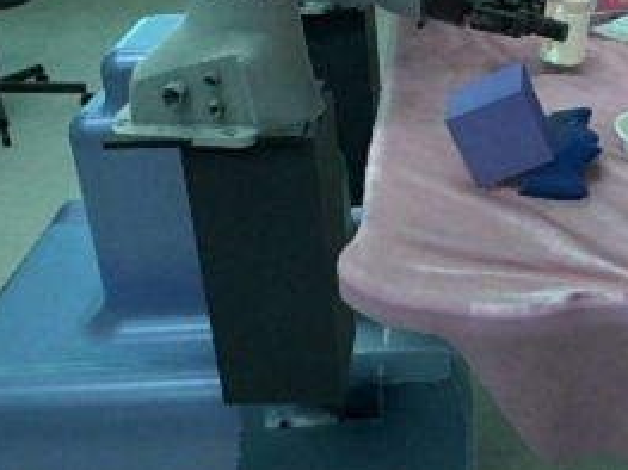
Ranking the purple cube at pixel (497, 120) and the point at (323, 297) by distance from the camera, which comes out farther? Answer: The point at (323, 297).
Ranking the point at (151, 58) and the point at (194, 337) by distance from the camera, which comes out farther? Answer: The point at (194, 337).
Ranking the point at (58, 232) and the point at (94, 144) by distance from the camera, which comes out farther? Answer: The point at (58, 232).
